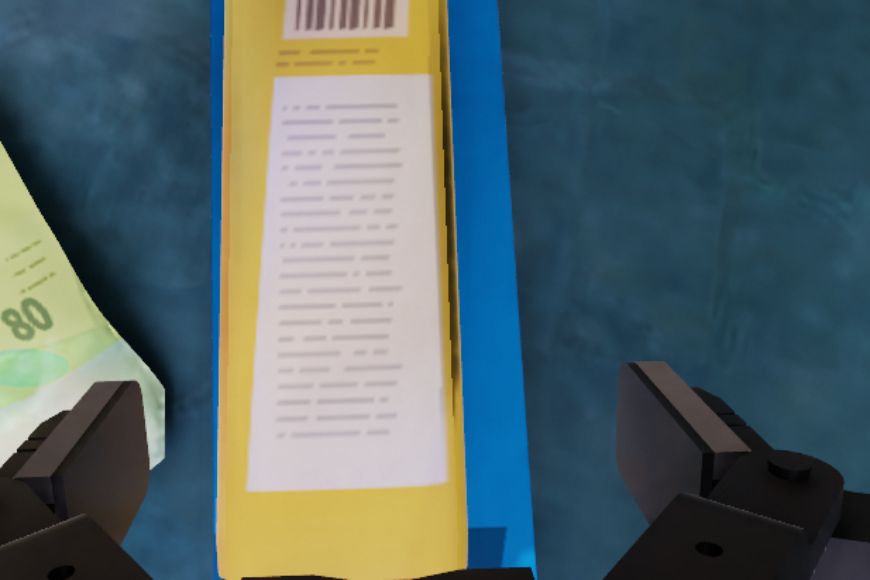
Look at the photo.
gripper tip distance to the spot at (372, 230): 4.7 centimeters
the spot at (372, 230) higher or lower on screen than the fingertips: higher
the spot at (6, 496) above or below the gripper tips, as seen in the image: below
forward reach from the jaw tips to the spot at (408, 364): 2.8 centimeters
